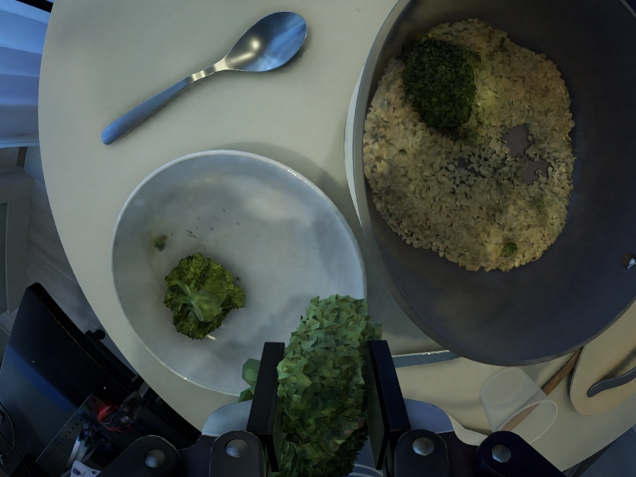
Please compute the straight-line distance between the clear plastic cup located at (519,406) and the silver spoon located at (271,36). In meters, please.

0.359

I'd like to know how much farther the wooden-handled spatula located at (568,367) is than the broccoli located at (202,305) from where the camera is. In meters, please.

0.077

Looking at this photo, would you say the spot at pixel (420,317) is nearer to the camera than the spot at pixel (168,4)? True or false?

True

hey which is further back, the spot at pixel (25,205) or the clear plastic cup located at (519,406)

spot at pixel (25,205)

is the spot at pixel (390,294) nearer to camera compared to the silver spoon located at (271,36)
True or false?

False

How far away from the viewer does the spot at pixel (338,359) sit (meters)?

0.092

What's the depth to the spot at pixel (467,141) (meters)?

0.199

